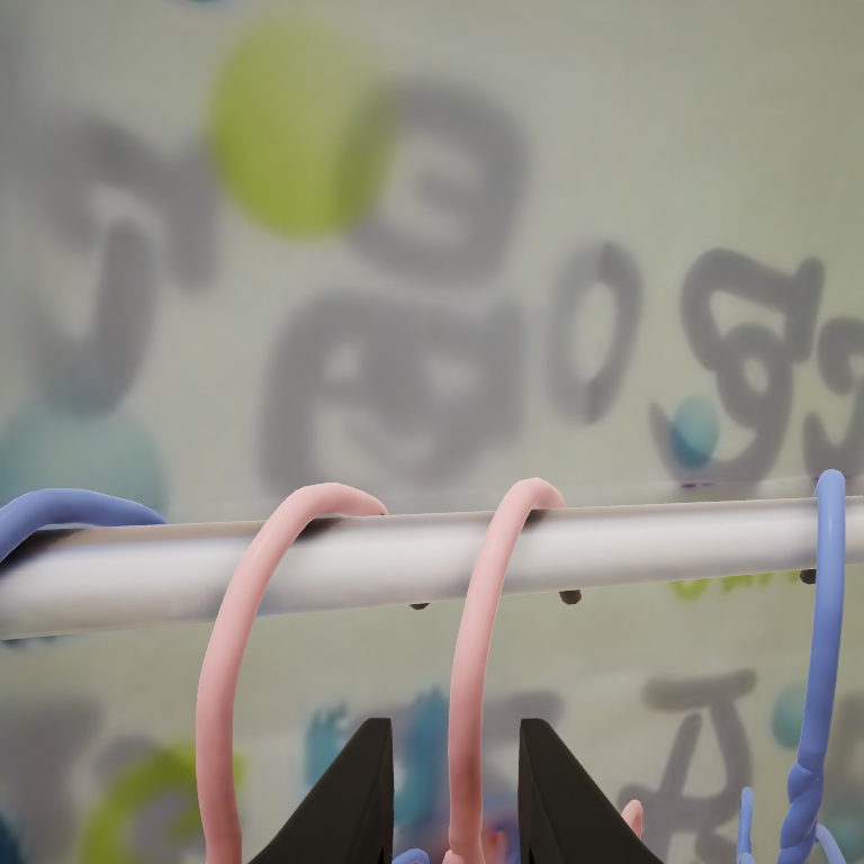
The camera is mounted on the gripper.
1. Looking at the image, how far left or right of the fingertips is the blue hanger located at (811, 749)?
Right 5.7 centimeters
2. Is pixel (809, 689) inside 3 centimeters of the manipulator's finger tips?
No
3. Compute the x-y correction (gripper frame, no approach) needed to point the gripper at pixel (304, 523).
Left 1.9 centimeters and up 2.8 centimeters
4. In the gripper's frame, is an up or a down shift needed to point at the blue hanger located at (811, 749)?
Down
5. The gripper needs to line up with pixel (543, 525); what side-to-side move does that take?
Right 1.2 centimeters
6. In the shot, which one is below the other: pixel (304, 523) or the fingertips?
The fingertips
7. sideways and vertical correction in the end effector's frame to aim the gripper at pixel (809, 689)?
Right 5.6 centimeters and down 1.1 centimeters
